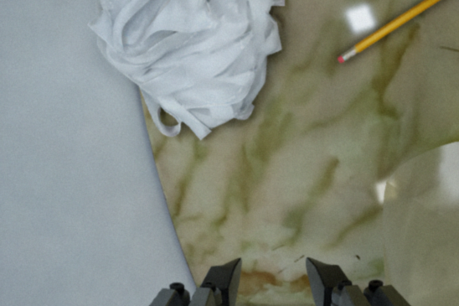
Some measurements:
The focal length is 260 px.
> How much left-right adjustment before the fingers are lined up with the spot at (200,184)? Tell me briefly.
3.5 in left, approximately.
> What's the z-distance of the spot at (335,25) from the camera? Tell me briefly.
9.0 in from the camera.
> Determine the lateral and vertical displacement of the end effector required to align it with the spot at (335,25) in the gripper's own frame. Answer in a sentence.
Move the gripper 2.3 in right and 7.5 in up.
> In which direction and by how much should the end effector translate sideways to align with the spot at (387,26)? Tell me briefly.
About 4.0 in right, I think.
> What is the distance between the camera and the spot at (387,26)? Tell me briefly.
Roughly 8.1 in from the viewpoint.
